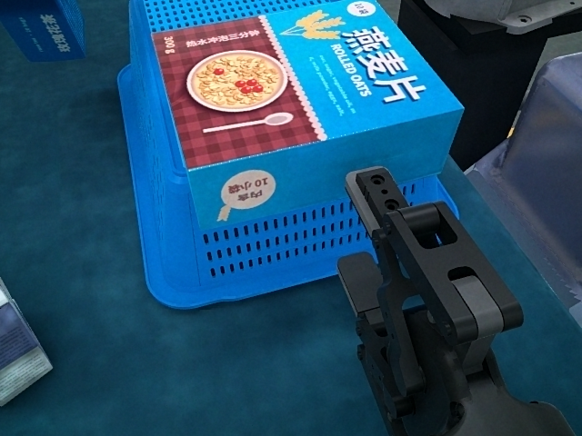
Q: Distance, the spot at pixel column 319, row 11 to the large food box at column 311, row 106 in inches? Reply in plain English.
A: A straight line from the spot at pixel column 319, row 11 to the large food box at column 311, row 106 would be 4.1 in long.
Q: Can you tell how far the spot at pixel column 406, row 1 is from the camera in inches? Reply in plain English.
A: From the lens, the spot at pixel column 406, row 1 is about 27.3 in away.
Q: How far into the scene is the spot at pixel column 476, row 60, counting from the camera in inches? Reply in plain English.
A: The range from the camera to the spot at pixel column 476, row 60 is 25.1 in.
